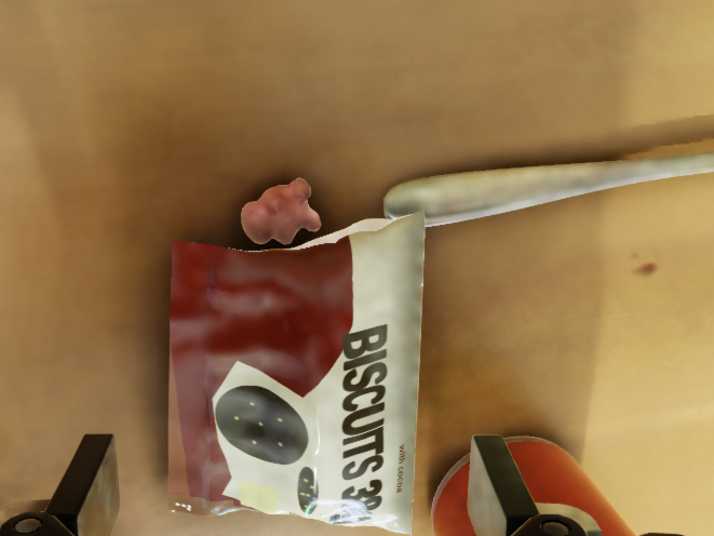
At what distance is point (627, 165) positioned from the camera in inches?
9.73

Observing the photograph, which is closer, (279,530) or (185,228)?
(185,228)

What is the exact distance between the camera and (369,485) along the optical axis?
239mm

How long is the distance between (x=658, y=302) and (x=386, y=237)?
4.36 inches

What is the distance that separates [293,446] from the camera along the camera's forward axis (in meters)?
0.225

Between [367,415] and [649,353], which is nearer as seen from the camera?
[367,415]

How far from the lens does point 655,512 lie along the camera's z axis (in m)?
0.311

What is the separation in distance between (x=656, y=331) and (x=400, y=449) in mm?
98

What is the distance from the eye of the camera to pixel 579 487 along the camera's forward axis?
25.8cm

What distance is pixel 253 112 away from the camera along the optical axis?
0.223 metres

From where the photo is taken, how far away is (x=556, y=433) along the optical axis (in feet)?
0.942

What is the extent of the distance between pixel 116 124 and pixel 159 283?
0.046 m

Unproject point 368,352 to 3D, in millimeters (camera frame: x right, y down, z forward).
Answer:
(3, 22, 218)

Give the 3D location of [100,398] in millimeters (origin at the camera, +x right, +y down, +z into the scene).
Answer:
(-74, 38, 244)

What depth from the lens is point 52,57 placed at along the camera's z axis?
206mm

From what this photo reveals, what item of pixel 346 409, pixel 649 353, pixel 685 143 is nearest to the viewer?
pixel 346 409

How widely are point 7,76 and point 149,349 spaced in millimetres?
84
